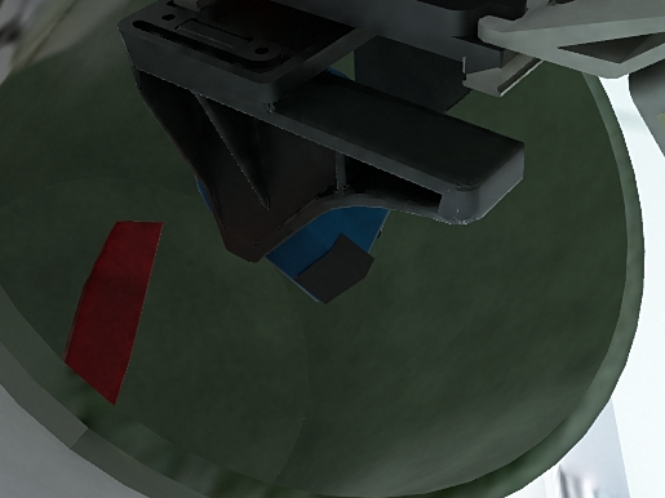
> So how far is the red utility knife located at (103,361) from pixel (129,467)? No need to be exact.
Looks like 16 cm.
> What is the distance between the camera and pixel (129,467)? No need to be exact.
Somewhere near 22 cm.
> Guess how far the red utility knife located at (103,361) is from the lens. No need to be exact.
It's about 38 cm away.
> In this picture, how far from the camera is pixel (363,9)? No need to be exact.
20 cm.
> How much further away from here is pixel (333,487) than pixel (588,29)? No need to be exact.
By about 20 cm.
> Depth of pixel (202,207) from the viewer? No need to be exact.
About 45 cm from the camera.
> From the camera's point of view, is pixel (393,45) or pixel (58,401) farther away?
I think pixel (393,45).
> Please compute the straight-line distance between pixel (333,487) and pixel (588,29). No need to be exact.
Looks like 24 cm.
